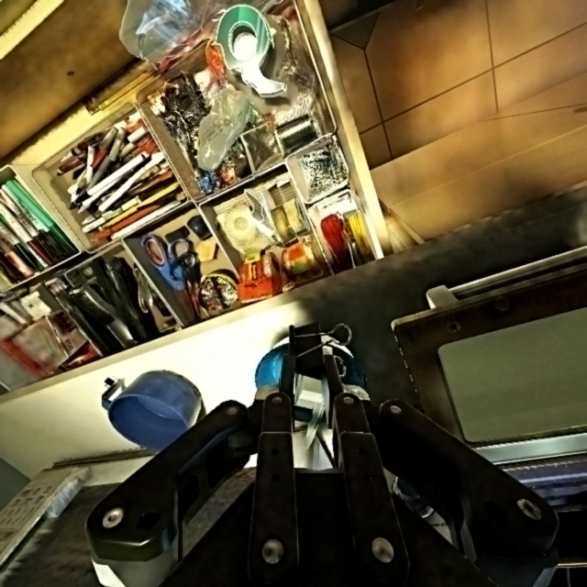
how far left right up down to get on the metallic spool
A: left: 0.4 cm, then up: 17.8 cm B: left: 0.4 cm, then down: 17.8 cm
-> A: left: 0.4 cm, then up: 17.8 cm
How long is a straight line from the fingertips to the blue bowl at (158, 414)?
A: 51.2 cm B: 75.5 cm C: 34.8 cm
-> C: 34.8 cm
